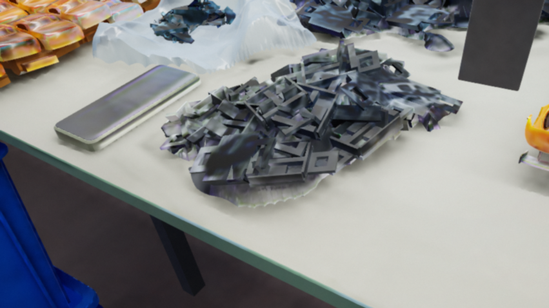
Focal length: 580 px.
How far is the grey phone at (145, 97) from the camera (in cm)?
65.8
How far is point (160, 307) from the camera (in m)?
1.372
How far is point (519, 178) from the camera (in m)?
0.462
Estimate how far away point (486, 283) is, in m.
0.382
